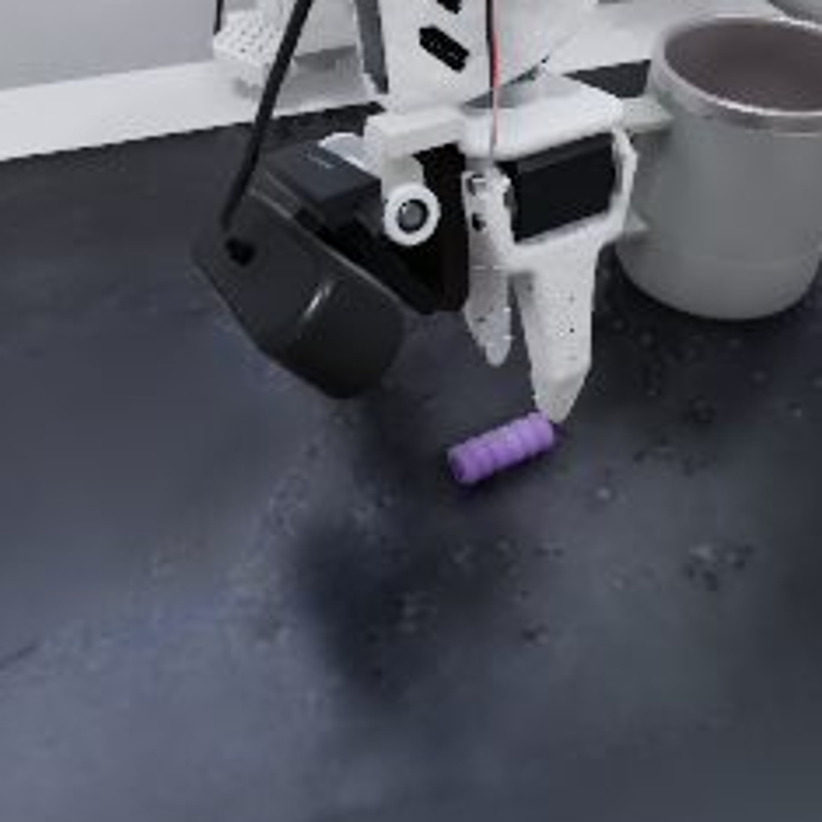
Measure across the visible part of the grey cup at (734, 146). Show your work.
Actual span: about 12.9 cm
Endpoints: (670, 304), (788, 17)
Span in pixels = sqrt((788 - 670)^2 + (304 - 17)^2) = 310 px
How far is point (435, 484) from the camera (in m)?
0.284
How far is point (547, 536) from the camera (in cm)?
26.8
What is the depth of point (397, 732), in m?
0.224
